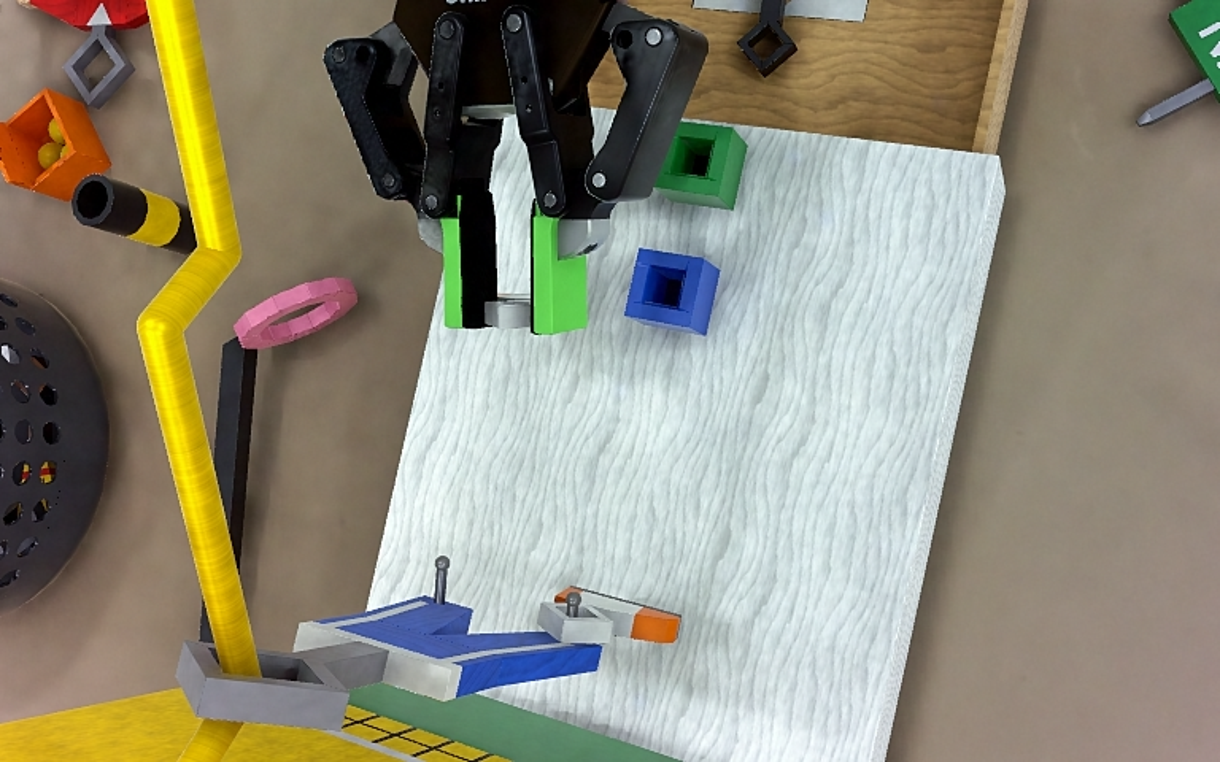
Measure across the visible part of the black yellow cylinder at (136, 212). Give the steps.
Actual span ≈ 2.6 cm
Edges: (129, 237), (144, 189)
Span in pixels = √((144 - 129)² + (237 - 189)²) = 50 px
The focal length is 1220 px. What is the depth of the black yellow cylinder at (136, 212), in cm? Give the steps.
Depth = focal length × actual span / span in pixels = 1220 × 2.6 / 50 = 63.4 cm
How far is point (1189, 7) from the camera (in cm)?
49.0
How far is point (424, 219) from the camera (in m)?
0.43
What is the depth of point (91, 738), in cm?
34.6
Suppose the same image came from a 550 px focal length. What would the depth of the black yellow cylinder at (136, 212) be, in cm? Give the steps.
Depth = focal length × actual span / span in pixels = 550 × 2.6 / 50 = 28.6 cm
